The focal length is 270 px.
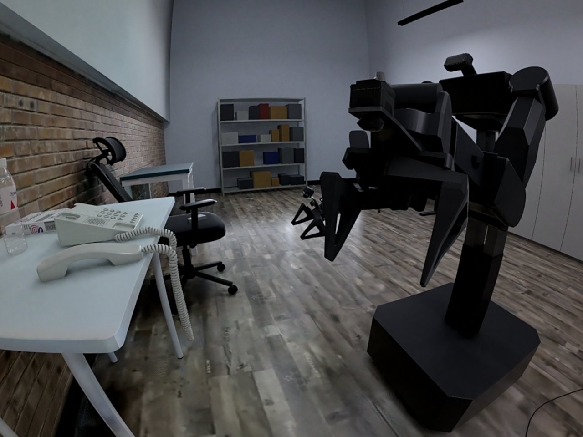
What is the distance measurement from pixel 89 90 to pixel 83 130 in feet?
0.956

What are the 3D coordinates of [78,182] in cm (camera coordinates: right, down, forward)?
(-117.2, -19.6, 115.4)

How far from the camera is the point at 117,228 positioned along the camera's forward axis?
53.1cm

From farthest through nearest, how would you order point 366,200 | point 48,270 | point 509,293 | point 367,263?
point 367,263 > point 509,293 > point 48,270 > point 366,200

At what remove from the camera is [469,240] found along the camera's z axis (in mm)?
823

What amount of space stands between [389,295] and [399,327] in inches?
27.34

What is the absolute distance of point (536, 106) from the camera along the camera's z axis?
391 mm

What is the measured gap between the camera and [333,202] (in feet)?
0.780

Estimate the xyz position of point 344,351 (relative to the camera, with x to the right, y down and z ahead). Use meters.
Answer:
(0.253, 0.634, 1.169)

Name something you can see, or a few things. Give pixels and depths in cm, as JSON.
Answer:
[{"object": "office chair", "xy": [204, 227], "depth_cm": 148.9}, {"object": "white telephone handset", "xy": [59, 264], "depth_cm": 32.5}, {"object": "white coiled phone cord", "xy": [181, 304], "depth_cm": 50.2}]

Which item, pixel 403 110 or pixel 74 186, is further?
pixel 74 186

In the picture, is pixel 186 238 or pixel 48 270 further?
pixel 186 238

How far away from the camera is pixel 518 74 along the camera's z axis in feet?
1.476

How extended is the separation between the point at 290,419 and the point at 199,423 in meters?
0.344

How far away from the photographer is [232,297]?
5.401 ft

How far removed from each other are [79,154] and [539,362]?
105.62 inches

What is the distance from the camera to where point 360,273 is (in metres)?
1.931

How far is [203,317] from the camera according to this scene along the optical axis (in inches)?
56.08
